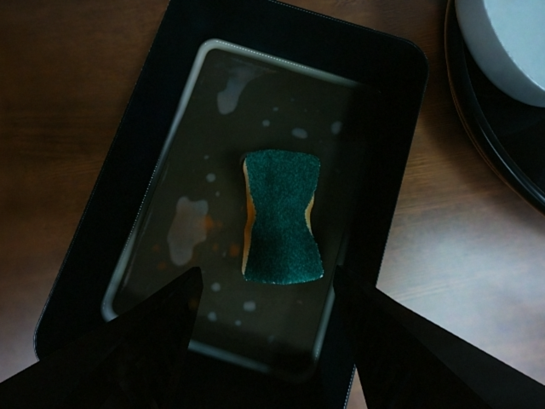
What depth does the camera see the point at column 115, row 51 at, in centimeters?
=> 17
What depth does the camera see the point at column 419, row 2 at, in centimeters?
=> 18
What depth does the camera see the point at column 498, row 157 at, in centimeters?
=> 14
